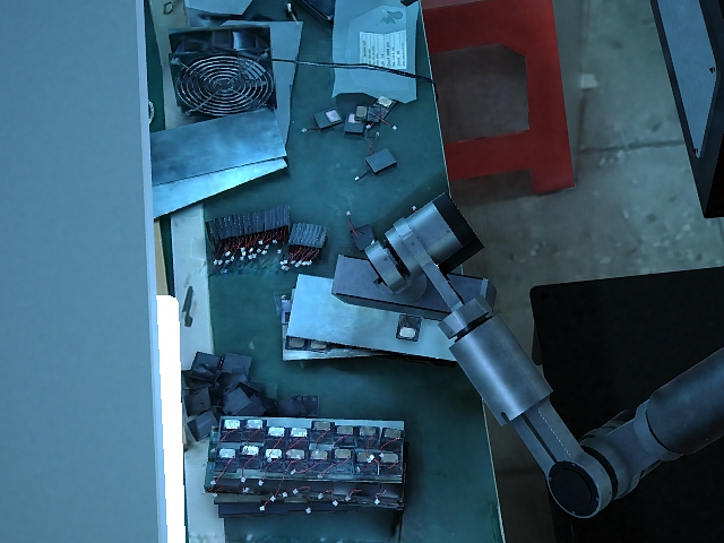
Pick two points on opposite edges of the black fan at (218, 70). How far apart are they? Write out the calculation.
Real size ≈ 12.6 cm
Edges: (170, 73), (274, 67)
Size in pixels = √((274 - 170)² + (73 - 67)²) = 104 px
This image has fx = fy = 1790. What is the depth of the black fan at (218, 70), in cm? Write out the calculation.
Depth = focal length × real size / size in pixels = 1790 × 12.6 / 104 = 216.9 cm
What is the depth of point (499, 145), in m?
2.965
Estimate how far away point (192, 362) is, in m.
2.045
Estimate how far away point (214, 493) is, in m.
1.898
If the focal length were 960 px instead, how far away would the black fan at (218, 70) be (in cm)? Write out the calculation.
Depth = focal length × real size / size in pixels = 960 × 12.6 / 104 = 116.3 cm
